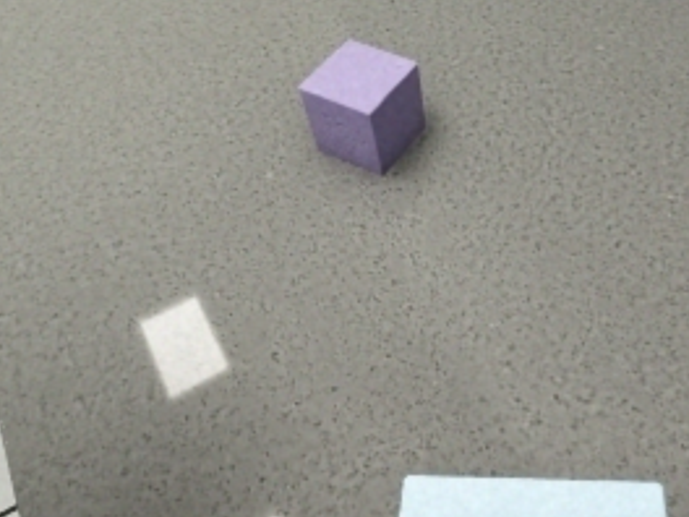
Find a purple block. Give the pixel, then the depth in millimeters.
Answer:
(371, 121), 386 millimeters

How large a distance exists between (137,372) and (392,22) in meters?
0.313

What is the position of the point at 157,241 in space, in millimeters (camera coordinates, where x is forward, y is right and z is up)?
(426, -103, 11)

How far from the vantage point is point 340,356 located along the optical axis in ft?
1.164

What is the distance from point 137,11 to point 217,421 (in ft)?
1.222

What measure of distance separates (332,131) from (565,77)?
6.75 inches

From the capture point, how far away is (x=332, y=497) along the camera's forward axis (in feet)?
1.029

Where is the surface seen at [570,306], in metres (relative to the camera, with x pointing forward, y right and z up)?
(0.342, 0.123, -0.026)

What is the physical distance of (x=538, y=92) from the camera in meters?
0.443

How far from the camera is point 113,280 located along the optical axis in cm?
41.4

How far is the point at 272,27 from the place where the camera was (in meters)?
0.536

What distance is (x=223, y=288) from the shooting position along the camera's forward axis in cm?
39.6

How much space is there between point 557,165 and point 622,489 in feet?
0.984

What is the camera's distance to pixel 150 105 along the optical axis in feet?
1.649

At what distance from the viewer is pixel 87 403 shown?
370 millimetres
